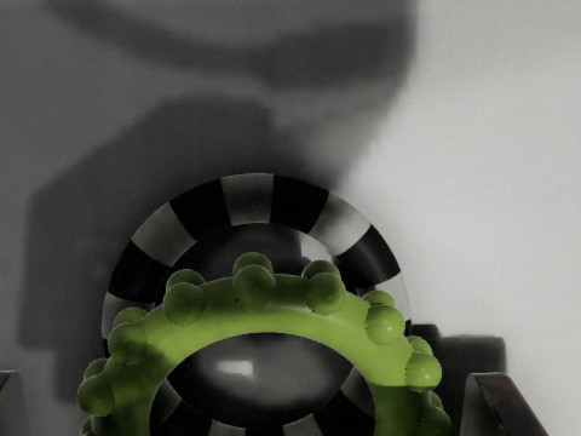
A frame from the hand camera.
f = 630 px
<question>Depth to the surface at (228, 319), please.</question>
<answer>about 0.102 m</answer>
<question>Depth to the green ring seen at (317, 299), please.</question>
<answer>about 0.101 m</answer>
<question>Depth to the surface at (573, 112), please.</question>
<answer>about 0.131 m</answer>
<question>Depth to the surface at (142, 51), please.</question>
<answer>about 0.124 m</answer>
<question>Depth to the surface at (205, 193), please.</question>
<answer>about 0.117 m</answer>
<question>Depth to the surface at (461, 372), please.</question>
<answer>about 0.133 m</answer>
